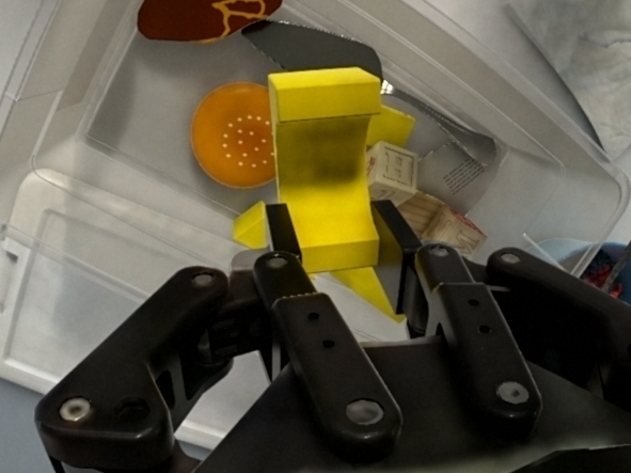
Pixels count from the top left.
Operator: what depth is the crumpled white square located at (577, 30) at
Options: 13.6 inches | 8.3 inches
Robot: 13.6 inches
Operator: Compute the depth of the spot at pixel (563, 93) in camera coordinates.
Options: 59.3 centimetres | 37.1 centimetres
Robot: 37.1 centimetres
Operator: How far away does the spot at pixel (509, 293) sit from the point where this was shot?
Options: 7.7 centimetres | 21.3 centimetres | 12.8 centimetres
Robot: 12.8 centimetres
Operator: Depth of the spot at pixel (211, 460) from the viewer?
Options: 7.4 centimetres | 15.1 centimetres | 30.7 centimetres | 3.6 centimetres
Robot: 7.4 centimetres
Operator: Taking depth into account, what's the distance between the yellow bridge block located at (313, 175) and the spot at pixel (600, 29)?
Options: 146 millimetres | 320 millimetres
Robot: 320 millimetres
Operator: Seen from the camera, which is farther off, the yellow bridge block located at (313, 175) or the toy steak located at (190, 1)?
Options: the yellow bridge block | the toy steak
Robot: the toy steak
